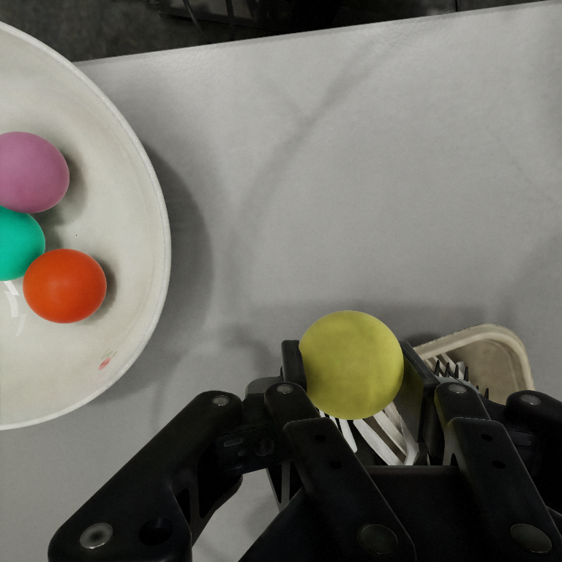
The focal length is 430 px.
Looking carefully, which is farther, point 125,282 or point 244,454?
point 125,282

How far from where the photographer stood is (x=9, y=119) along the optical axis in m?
0.221

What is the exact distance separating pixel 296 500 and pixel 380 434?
23.1cm

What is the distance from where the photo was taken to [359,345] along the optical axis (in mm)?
143

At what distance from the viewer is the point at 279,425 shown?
4.23 inches

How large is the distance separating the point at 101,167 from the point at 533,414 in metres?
0.222

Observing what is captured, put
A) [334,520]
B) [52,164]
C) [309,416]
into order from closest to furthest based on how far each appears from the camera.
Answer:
[334,520] < [309,416] < [52,164]

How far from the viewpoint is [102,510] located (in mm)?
80

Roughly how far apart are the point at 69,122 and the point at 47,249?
0.074m

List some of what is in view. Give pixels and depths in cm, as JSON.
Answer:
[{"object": "yellow ball", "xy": [342, 366], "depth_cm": 14.1}, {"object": "orange red ball", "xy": [77, 278], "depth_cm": 21.3}, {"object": "white plastic fork", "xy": [368, 436], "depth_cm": 28.0}]

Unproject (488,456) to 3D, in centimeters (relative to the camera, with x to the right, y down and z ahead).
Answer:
(4.3, 3.7, 9.0)

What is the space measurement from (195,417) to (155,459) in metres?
0.017

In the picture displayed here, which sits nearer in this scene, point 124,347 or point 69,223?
point 124,347

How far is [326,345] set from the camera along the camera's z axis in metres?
0.146

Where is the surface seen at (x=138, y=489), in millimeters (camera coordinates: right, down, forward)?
(-28, 41, 85)

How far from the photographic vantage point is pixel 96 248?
0.808 feet

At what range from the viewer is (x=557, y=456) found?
0.391 ft

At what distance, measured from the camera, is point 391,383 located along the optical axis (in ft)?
0.475
